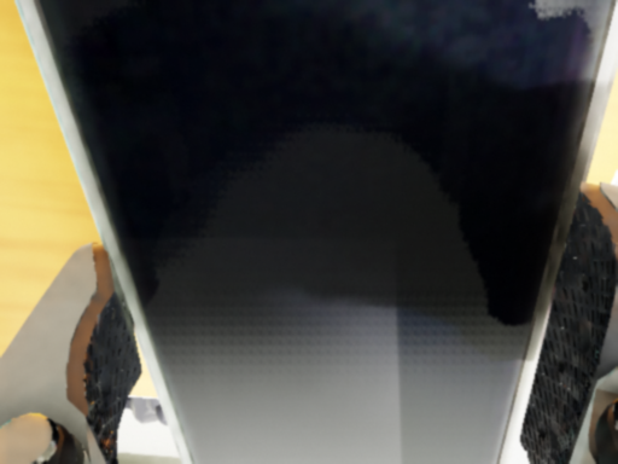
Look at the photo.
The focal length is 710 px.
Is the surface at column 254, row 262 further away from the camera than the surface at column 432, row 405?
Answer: Nope.
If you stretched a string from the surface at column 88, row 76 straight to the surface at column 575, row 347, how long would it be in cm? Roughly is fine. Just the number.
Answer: 8
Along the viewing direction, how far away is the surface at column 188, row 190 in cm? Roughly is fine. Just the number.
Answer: 11
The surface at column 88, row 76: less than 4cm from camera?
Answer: Nope.
